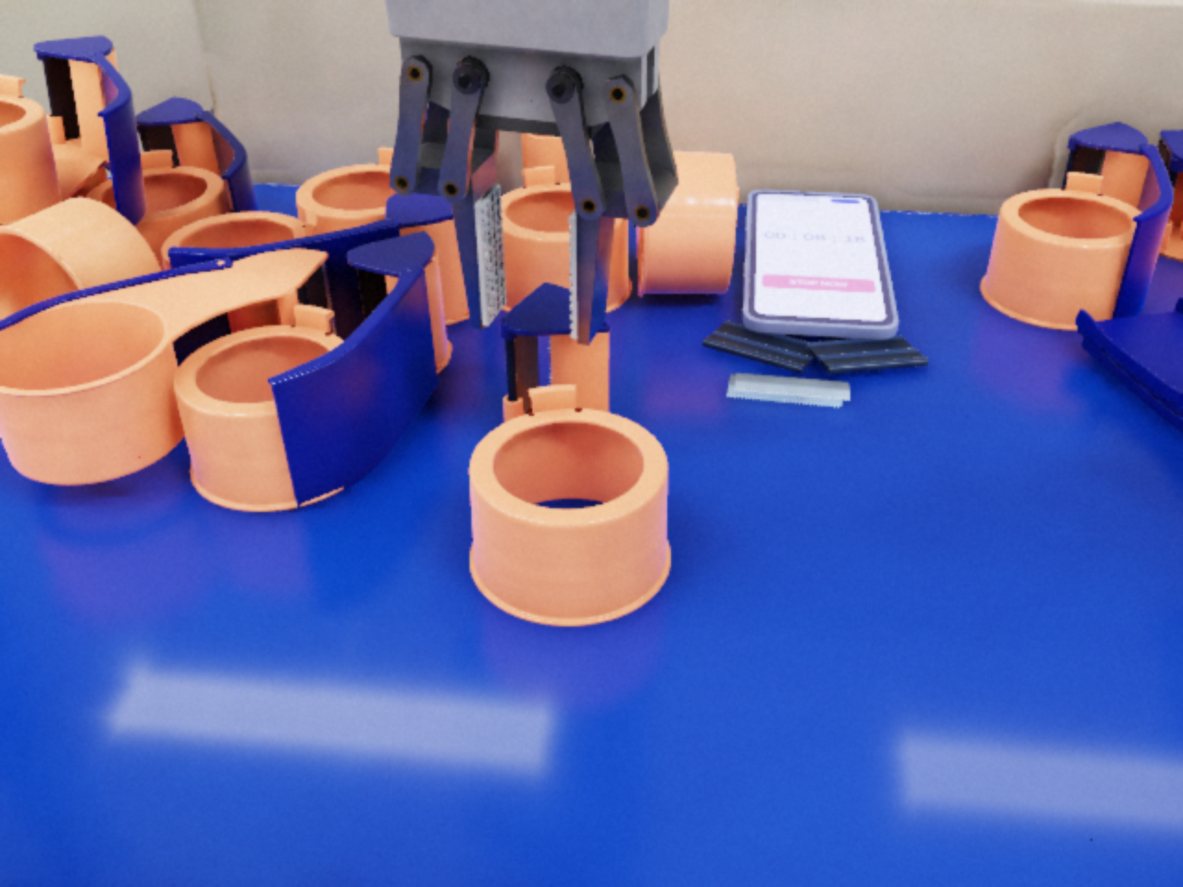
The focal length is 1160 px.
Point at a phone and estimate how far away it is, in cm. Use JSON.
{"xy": [821, 250], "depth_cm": 66.9}
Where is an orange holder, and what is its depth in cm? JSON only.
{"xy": [1113, 226], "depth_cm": 63.7}
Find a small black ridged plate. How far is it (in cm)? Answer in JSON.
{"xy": [877, 355], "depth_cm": 58.3}
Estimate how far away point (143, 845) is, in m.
0.357
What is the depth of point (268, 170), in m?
0.779
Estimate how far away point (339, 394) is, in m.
0.476
